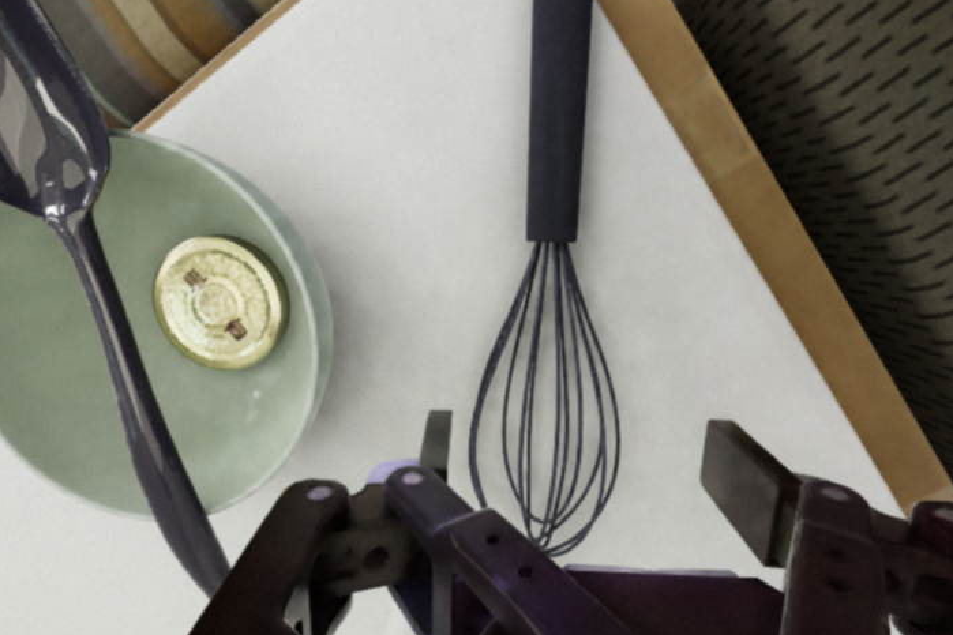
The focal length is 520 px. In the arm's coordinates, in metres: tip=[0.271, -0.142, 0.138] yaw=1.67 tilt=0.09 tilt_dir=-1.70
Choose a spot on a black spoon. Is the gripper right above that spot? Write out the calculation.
Black spoon: at (19, 157)
Spot straight below the gripper: (554, 355)
Gap right in the picture ≈ -0.187 m
Gap up in the picture ≈ 0.083 m
Picture right, in the arm's axes = (cos(yaw), sin(yaw)) = (cos(1.67), sin(1.67)) = (-0.099, 0.995)
Picture up, in the arm's axes = (-sin(yaw), cos(yaw)) = (-0.995, -0.099)
Move = gap right × picture right + gap up × picture up = -0.187 × (-0.099, 0.995) + 0.083 × (-0.995, -0.099) = (-0.064, -0.194) m
New position = tip + move = (0.271, -0.142) + (-0.064, -0.194) = (0.207, -0.336) m
Distance to move = √((-0.064)² + (-0.194)²) = 0.204 m
Lined up (within 0.02 m)? 0.204 ≥ 0.02, so no
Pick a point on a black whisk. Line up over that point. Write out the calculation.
Black whisk: at (567, 71)
Spot straight below the gripper: (554, 355)
Gap right in the picture ≈ -0.003 m
Gap up in the picture ≈ 0.120 m
Picture right, in the arm's axes = (cos(yaw), sin(yaw)) = (cos(1.67), sin(1.67)) = (-0.099, 0.995)
Picture up, in the arm's axes = (-sin(yaw), cos(yaw)) = (-0.995, -0.099)
Move = gap right × picture right + gap up × picture up = -0.003 × (-0.099, 0.995) + 0.120 × (-0.995, -0.099) = (-0.119, -0.015) m
New position = tip + move = (0.271, -0.142) + (-0.119, -0.015) = (0.152, -0.157) m
Distance to move = √((-0.119)² + (-0.015)²) = 0.120 m
Lined up already (within 0.02 m)? 0.120 ≥ 0.02, so no
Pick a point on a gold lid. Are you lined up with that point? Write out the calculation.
Gold lid: at (237, 285)
Spot straight below the gripper: (554, 355)
Gap right in the picture ≈ -0.151 m
Gap up in the picture ≈ 0.030 m
Picture right, in the arm's axes = (cos(yaw), sin(yaw)) = (cos(1.67), sin(1.67)) = (-0.099, 0.995)
Picture up, in the arm's axes = (-sin(yaw), cos(yaw)) = (-0.995, -0.099)
Move = gap right × picture right + gap up × picture up = -0.151 × (-0.099, 0.995) + 0.030 × (-0.995, -0.099) = (-0.015, -0.153) m
New position = tip + move = (0.271, -0.142) + (-0.015, -0.153) = (0.256, -0.295) m
Distance to move = √((-0.015)² + (-0.153)²) = 0.154 m
Lined up (within 0.02 m)? 0.154 ≥ 0.02, so no
